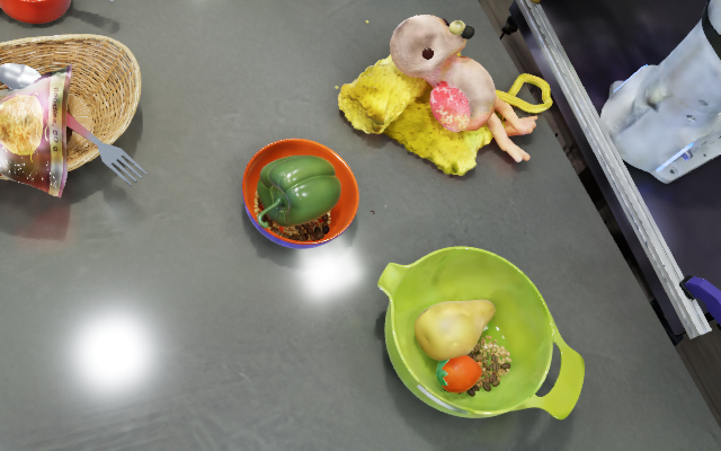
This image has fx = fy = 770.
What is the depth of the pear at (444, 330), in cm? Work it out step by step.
True size ~ 7.8 cm
Edge pixels: (414, 332), (484, 329)
Size in pixels = sqrt((484 - 414)**2 + (332 - 329)**2) = 70 px
Distance = focal length * true size / size in pixels = 770 * 7.8 / 70 = 85.8 cm
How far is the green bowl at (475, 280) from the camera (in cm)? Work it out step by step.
True size ~ 19.0 cm
Edge pixels: (479, 418), (482, 249)
Size in pixels = sqrt((482 - 479)**2 + (418 - 249)**2) = 169 px
Distance = focal length * true size / size in pixels = 770 * 19.0 / 169 = 86.6 cm
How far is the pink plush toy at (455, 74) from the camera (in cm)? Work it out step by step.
True size ~ 23.9 cm
Edge pixels: (411, 16), (521, 161)
Size in pixels = sqrt((521 - 411)**2 + (161 - 16)**2) = 182 px
Distance = focal length * true size / size in pixels = 770 * 23.9 / 182 = 101.1 cm
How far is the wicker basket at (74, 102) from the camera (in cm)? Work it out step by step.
True size ~ 14.0 cm
Edge pixels: (39, 37), (136, 111)
Size in pixels = sqrt((136 - 39)**2 + (111 - 37)**2) = 122 px
Distance = focal length * true size / size in pixels = 770 * 14.0 / 122 = 88.4 cm
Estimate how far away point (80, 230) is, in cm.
84.8
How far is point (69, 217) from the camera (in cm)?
85.1
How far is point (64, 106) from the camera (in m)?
0.826
